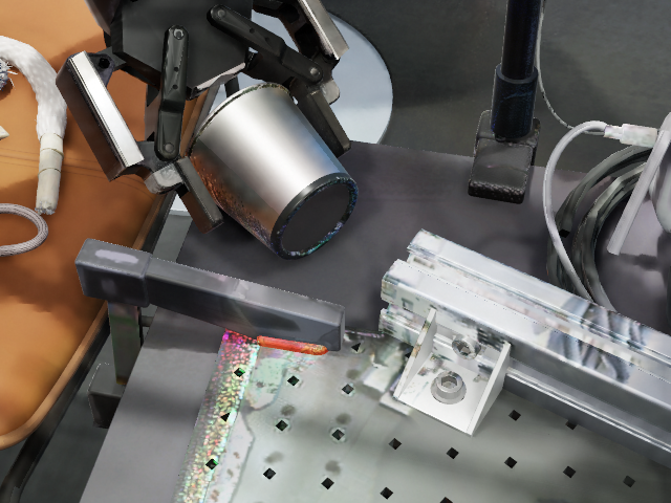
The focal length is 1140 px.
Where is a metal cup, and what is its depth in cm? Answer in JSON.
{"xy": [265, 194], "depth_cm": 55.5}
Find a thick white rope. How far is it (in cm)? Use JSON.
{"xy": [50, 100], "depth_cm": 74.8}
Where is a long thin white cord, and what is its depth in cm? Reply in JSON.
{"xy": [9, 249], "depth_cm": 66.1}
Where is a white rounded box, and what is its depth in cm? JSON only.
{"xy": [661, 200], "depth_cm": 52.4}
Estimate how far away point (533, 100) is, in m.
0.624
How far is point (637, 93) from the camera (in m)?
1.928
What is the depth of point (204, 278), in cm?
52.4
